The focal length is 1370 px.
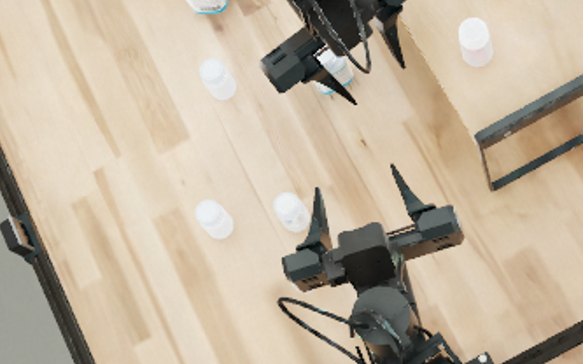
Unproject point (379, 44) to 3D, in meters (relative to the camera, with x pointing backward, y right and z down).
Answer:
(-1.711, 0.109, -0.171)

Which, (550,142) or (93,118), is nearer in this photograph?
(550,142)

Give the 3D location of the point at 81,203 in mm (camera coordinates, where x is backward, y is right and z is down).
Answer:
(-1731, -265, 28)

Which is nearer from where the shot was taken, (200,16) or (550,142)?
(550,142)

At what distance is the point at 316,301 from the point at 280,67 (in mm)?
320

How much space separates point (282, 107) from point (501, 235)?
1.057ft

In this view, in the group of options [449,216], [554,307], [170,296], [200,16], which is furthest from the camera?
[200,16]

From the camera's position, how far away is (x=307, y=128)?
5.564 feet

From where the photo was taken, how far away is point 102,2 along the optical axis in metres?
1.819

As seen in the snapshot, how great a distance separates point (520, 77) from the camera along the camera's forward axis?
149.8cm

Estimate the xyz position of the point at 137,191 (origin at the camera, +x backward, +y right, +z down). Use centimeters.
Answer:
(-171.9, -19.3, 1.2)

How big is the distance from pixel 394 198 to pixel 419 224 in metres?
0.260

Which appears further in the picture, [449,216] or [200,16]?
[200,16]

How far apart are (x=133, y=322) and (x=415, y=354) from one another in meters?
0.462

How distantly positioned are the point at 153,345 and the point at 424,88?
17.95 inches

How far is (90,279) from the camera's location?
5.561 feet

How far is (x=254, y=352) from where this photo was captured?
1.617 meters

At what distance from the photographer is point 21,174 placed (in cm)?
176.3

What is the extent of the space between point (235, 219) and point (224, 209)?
0.78 inches

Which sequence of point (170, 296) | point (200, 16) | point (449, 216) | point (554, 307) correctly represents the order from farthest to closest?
point (200, 16), point (170, 296), point (554, 307), point (449, 216)

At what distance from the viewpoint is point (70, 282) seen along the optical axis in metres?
1.699

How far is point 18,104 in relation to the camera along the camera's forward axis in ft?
5.897

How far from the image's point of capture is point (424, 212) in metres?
1.385
